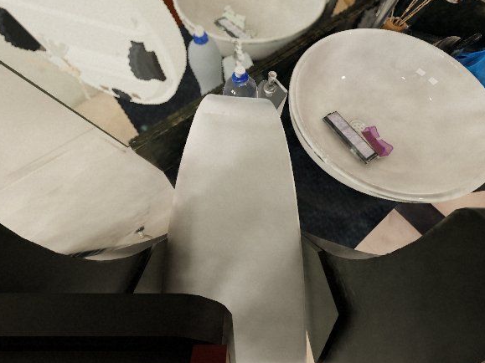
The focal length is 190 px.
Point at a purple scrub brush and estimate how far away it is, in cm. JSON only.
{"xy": [382, 149], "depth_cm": 45.2}
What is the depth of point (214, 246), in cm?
8.9
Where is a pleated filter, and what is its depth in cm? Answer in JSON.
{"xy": [358, 147], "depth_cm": 44.7}
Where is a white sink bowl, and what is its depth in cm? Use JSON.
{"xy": [390, 84], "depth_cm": 51.0}
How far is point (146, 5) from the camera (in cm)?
20.6
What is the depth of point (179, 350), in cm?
1.5
